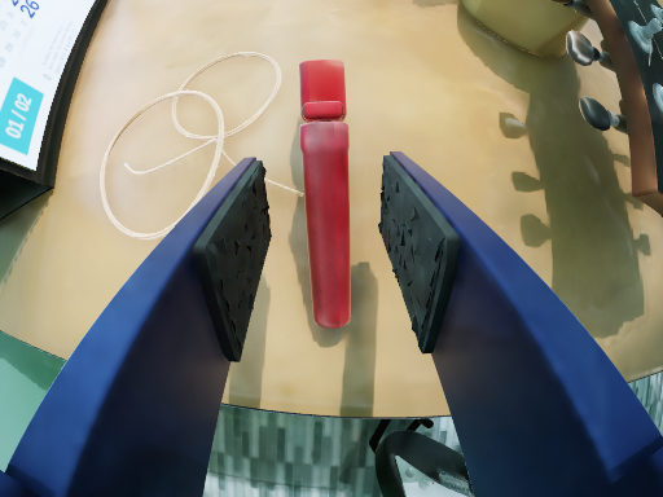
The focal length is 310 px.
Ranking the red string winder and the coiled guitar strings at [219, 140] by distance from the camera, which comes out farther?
The coiled guitar strings.
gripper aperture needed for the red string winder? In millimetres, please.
13 mm.
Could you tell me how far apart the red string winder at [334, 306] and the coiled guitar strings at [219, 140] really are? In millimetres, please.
88 mm.
